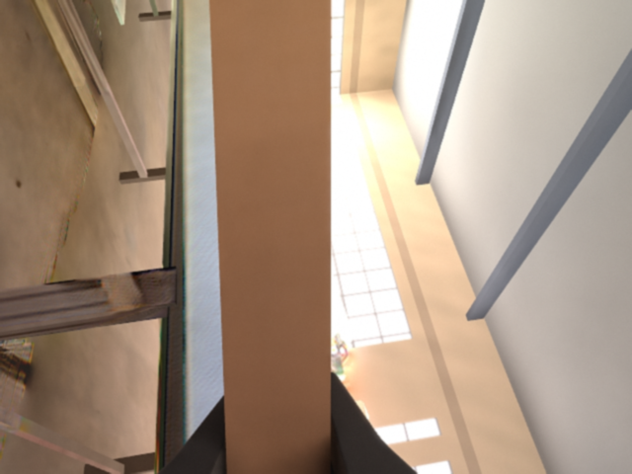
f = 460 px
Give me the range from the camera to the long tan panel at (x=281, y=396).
3.0 inches
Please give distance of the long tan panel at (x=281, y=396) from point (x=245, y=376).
0.3 inches
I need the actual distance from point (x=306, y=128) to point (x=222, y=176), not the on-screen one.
0.6 inches
